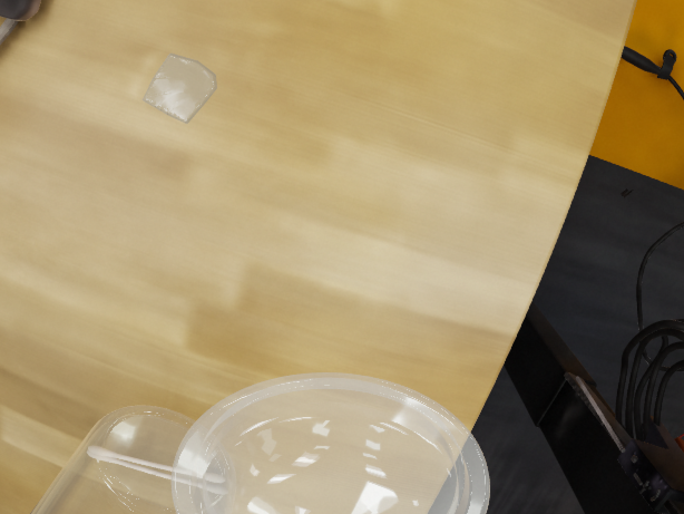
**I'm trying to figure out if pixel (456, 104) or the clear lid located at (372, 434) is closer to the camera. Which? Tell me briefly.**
Closer: the clear lid located at (372, 434)

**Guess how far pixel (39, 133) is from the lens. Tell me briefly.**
0.241 m or so.

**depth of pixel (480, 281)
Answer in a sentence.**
The depth is 0.262 m.

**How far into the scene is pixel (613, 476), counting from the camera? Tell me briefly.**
Roughly 0.507 m.

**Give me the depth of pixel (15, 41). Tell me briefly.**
Somewhere near 0.228 m.

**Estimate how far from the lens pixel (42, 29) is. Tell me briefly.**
0.226 m from the camera.

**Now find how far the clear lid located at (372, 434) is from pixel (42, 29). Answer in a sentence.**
I get 0.219 m.

